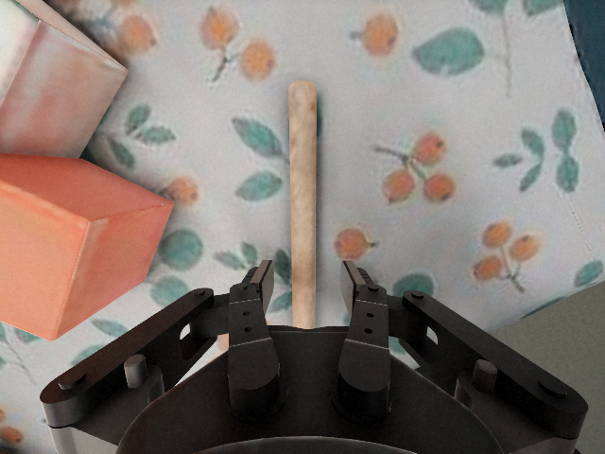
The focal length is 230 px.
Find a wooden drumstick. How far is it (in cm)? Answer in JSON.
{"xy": [299, 183], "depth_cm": 14.6}
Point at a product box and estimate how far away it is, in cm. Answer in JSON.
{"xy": [71, 78], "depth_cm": 12.2}
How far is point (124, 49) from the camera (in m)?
0.14
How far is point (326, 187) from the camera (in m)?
0.16
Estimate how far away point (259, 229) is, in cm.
17.0
